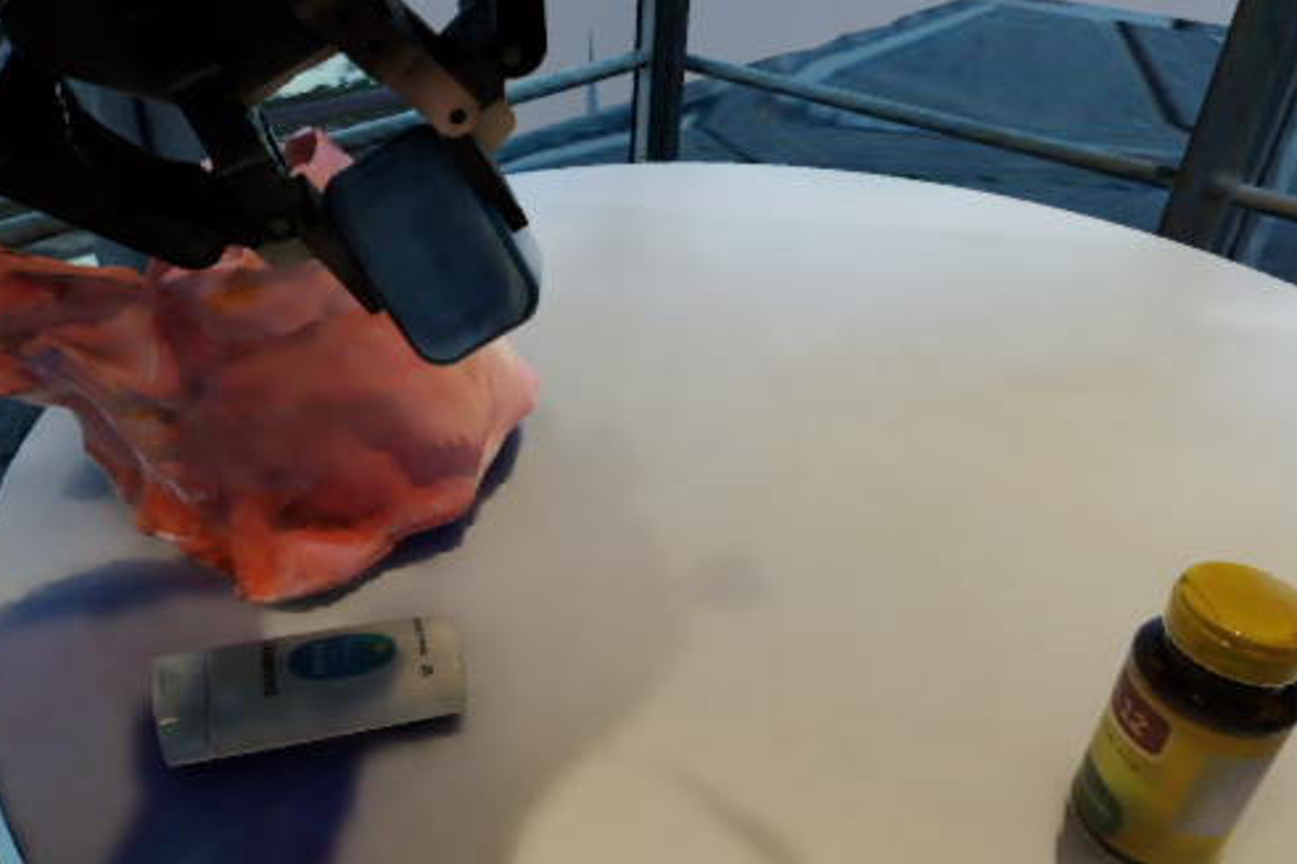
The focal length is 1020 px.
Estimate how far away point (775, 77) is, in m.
1.742
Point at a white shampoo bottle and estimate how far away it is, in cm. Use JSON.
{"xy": [368, 677], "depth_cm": 39.1}
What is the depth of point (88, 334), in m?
0.416
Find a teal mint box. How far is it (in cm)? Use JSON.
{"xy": [476, 262], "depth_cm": 26.5}
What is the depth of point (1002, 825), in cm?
37.2
